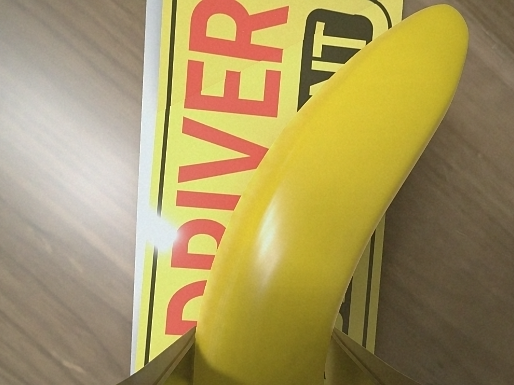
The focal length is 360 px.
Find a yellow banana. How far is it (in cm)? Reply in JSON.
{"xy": [267, 285], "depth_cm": 7.6}
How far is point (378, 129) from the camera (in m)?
0.078
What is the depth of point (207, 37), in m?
0.144
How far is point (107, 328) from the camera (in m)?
0.150
